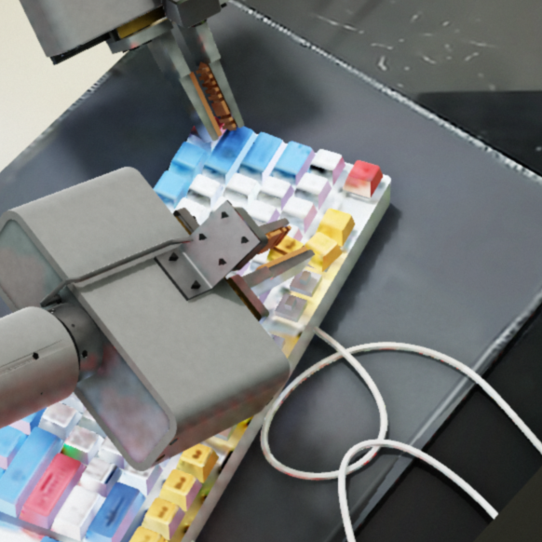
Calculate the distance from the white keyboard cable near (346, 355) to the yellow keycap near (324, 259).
The actual distance between the white keyboard cable near (346, 355) and the yellow keycap near (324, 259) is close to 0.05 m.
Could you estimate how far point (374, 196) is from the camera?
In camera coordinates, point (374, 196) has a depth of 1.27 m.
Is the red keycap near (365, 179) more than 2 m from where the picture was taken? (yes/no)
No.
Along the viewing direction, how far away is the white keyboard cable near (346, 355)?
The distance from the camera to the white keyboard cable near (346, 355) is 1.22 m.
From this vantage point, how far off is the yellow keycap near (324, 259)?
The yellow keycap near (324, 259) sits 1.23 m from the camera.
